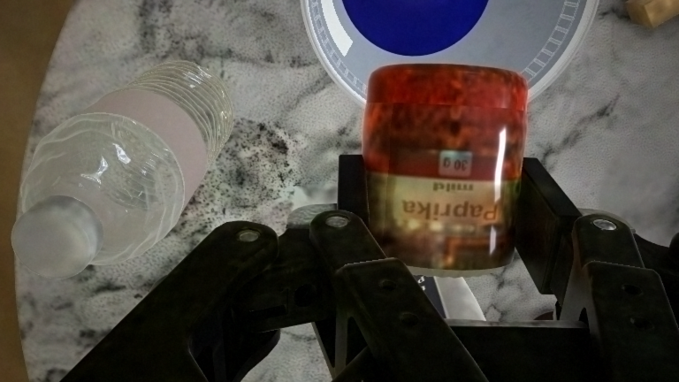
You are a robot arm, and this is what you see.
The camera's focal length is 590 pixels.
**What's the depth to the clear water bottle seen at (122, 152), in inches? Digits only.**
9.0

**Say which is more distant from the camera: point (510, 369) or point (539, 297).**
point (539, 297)

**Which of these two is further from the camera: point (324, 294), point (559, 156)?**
point (559, 156)

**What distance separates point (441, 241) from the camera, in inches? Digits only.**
5.7

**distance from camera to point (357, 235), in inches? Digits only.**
4.7

